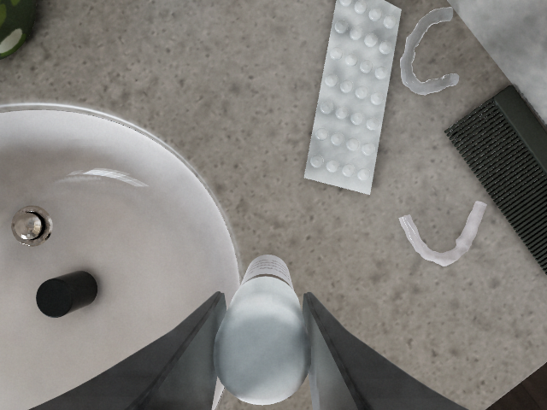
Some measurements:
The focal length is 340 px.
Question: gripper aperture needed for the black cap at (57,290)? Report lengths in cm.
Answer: about 4.1 centimetres

